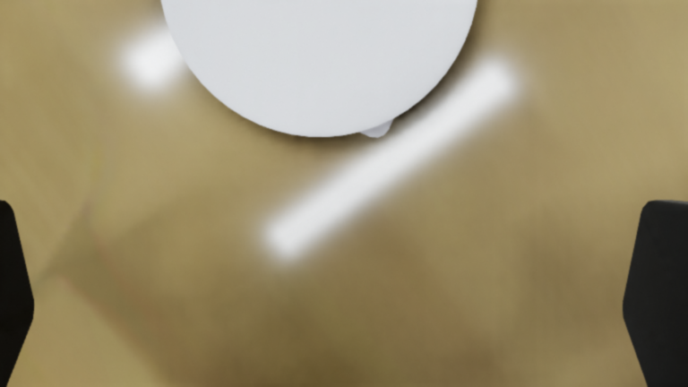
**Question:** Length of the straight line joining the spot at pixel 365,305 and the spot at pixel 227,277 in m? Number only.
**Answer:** 0.027

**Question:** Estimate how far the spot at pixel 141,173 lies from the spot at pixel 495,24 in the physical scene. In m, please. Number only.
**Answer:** 0.071

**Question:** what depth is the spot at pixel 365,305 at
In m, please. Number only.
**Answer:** 0.127

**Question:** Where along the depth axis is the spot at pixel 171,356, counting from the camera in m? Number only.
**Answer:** 0.128

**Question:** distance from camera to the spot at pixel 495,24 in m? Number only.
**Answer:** 0.118

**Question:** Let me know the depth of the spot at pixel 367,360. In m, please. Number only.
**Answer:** 0.129

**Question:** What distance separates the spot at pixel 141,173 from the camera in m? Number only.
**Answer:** 0.122

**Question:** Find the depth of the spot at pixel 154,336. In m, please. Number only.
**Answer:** 0.128

